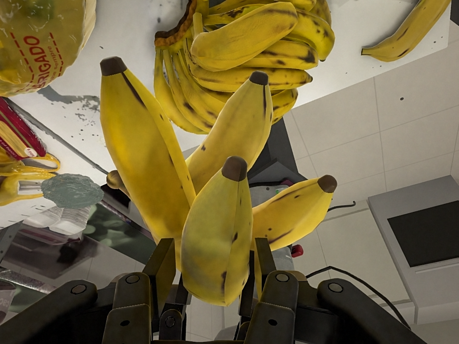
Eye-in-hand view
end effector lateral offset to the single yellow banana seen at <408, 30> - Right 26 cm
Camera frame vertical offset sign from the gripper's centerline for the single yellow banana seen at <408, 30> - Up
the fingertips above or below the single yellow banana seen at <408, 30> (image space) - Below
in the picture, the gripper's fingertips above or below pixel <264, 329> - Above
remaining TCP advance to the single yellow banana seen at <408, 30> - 30 cm
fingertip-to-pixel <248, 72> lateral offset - Right 3 cm
